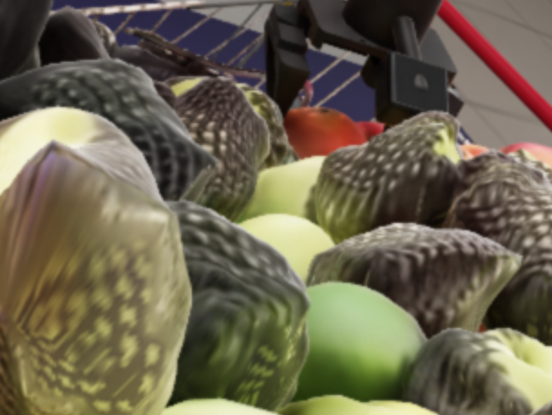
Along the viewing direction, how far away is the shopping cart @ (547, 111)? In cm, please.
192.1 centimeters
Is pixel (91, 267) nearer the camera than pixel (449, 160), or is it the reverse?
pixel (91, 267)
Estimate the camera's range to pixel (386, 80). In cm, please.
84.8 centimeters
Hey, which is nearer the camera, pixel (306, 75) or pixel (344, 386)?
pixel (344, 386)
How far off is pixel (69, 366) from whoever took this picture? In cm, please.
38.0 centimeters
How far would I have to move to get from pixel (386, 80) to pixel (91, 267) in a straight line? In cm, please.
50.3 centimeters
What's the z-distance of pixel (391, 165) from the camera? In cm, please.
74.4 centimeters
